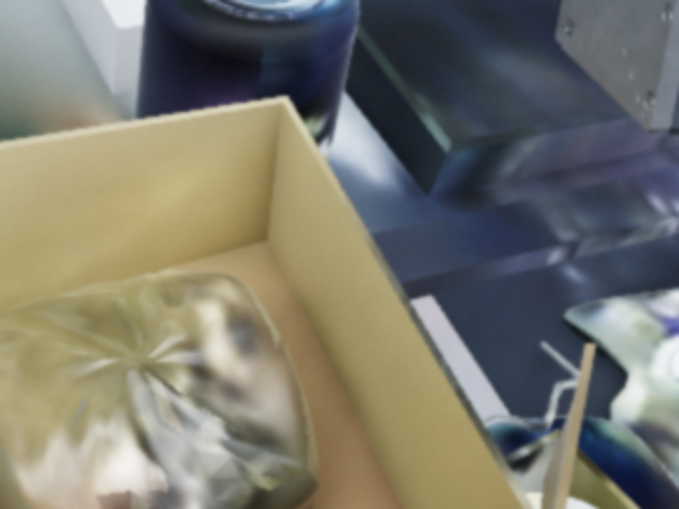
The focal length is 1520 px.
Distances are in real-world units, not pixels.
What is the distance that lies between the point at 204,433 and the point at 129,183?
0.134m

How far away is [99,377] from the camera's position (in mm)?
607

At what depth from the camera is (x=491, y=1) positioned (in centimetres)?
106.2

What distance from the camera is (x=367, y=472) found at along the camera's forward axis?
656mm

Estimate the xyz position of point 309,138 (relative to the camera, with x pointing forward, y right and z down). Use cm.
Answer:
(68.0, -1.4, -5.2)

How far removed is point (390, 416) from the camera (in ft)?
2.110

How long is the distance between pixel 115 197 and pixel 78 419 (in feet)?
0.406

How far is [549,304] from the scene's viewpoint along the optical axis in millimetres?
864

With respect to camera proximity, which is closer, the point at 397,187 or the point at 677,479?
the point at 677,479

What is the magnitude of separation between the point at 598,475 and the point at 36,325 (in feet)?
0.843

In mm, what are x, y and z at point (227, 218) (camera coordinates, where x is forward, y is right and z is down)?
(723, -53, -17)

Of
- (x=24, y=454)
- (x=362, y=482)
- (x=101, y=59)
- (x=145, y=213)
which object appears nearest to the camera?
(x=24, y=454)

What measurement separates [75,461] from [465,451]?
150 millimetres

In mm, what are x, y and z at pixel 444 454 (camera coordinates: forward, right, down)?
(600, 41, 79)

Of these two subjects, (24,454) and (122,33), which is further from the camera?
(122,33)

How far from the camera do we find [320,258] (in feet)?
2.252

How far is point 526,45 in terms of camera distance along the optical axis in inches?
40.60

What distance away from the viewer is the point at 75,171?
65.7cm

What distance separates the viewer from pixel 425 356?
60.1cm

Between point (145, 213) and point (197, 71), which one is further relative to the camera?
point (197, 71)

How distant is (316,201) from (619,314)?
0.827 feet

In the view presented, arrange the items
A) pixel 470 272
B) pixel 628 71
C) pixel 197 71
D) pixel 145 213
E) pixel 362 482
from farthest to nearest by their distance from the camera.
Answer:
pixel 470 272, pixel 197 71, pixel 145 213, pixel 362 482, pixel 628 71

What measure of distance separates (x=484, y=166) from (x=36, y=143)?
35.1 centimetres
